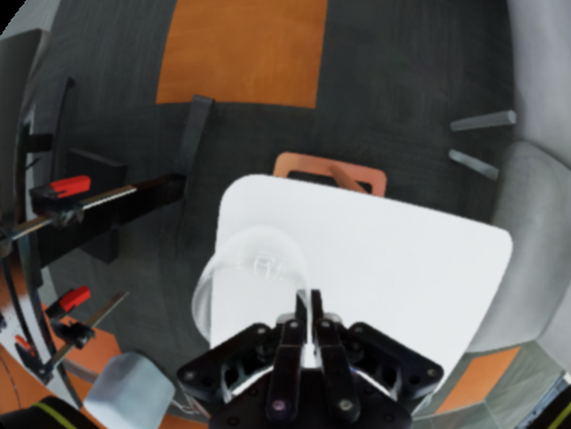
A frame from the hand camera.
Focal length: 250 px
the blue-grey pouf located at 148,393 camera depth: 0.962 m
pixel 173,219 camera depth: 0.832 m
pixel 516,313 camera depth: 0.480 m
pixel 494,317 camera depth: 0.491 m
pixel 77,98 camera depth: 0.808 m
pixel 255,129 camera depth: 0.832 m
